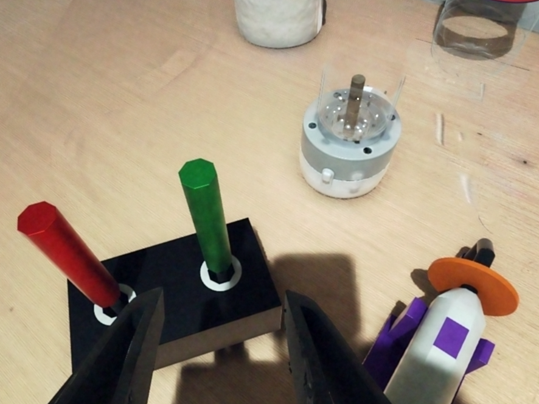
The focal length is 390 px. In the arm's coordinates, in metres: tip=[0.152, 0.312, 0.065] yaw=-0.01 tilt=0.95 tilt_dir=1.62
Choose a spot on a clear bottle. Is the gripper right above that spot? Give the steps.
Clear bottle: pixel (471, 50)
Spot straight below the gripper: (243, 376)
Error right in the picture ≈ 0.170 m
Error up in the picture ≈ 0.211 m
Picture right, in the arm's axes = (cos(yaw), sin(yaw)) = (cos(-0.01), sin(-0.01)) = (1.000, -0.010)
Picture up, in the arm's axes = (-sin(yaw), cos(yaw)) = (0.010, 1.000)
Move = error right × picture right + error up × picture up = 0.170 × (1.000, -0.010) + 0.211 × (0.010, 1.000) = (0.172, 0.209) m
Goal = tip + move = (0.152, 0.312) + (0.172, 0.209) = (0.324, 0.521) m
Distance to move = √(0.172² + 0.209²) = 0.271 m
Lined up (within 0.02 m)? 0.271 ≥ 0.02, so no
